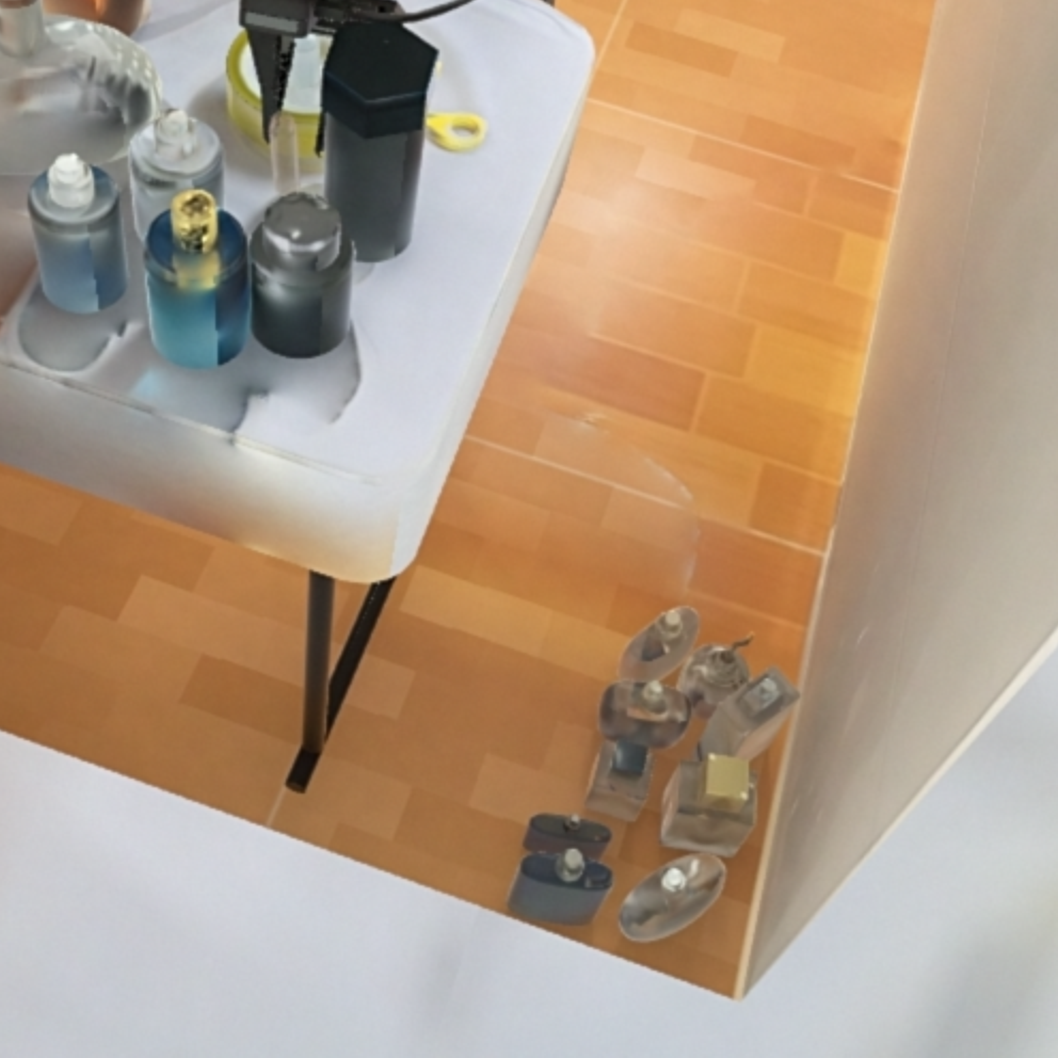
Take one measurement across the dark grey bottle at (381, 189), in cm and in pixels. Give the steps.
Actual size: about 5.9 cm
Edge pixels: (322, 186), (418, 192)
Size in the image = sqrt((418 - 322)^2 + (192 - 186)^2) = 96 px
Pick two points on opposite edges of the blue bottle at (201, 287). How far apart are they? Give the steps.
Actual size: about 5.8 cm
Edge pixels: (147, 290), (249, 286)
Size in the image = sqrt((249 - 147)^2 + (290 - 286)^2) = 102 px
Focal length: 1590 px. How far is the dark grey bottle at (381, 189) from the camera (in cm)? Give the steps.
Depth = focal length * actual size / size in the image = 1590 * 5.9 / 96 = 97.7 cm
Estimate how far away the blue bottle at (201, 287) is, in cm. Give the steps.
Depth = focal length * actual size / size in the image = 1590 * 5.8 / 102 = 90.4 cm
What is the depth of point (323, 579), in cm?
111.5
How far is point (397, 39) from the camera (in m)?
0.924
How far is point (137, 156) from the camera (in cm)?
95.5
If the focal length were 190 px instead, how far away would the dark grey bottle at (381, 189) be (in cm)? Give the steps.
Depth = focal length * actual size / size in the image = 190 * 5.9 / 96 = 11.7 cm
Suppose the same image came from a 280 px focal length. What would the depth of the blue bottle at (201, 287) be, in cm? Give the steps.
Depth = focal length * actual size / size in the image = 280 * 5.8 / 102 = 15.9 cm
